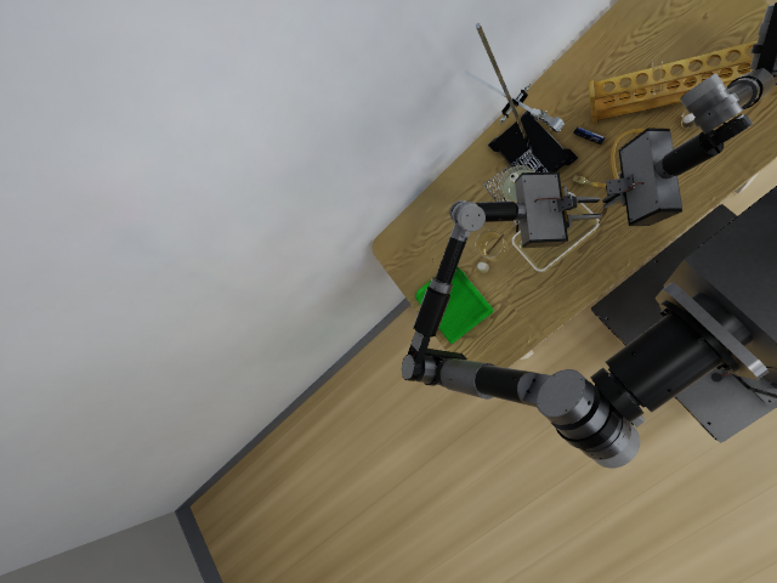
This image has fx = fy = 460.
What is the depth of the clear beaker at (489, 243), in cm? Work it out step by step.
Real size ≈ 9.9 cm
Edge pixels: (479, 233), (503, 257)
Apparent size = √((503 − 479)² + (257 − 233)²) = 34 px
Depth = focal length × real size / apparent size = 460 × 9.9 / 34 = 133.9 cm
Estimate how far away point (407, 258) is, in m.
1.476
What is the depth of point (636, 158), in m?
0.827
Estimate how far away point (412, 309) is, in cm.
225.9
